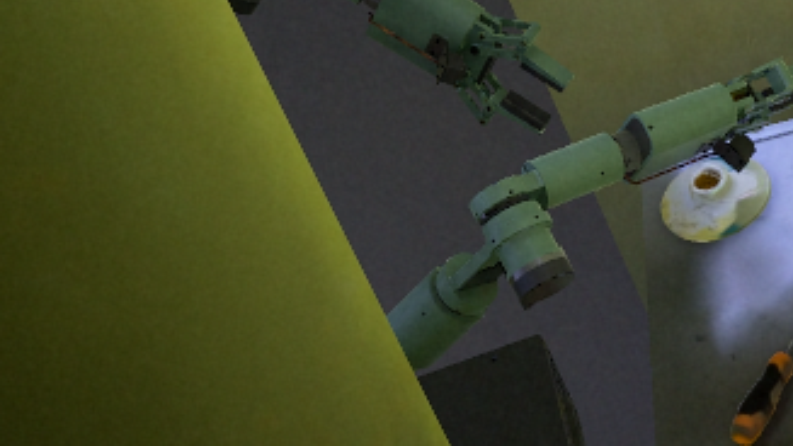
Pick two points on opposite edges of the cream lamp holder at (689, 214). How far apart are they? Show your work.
Physical size ~ 11.3 cm
Edge pixels: (662, 199), (768, 199)
Apparent size = 768 - 662 = 106 px
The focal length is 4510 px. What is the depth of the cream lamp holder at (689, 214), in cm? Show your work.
Depth = focal length * physical size / apparent size = 4510 * 11.3 / 106 = 480.8 cm
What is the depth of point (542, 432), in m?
5.003
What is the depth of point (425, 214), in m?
5.884
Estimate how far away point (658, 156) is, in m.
4.072
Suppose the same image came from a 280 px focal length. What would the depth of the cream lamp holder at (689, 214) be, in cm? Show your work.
Depth = focal length * physical size / apparent size = 280 * 11.3 / 106 = 29.8 cm
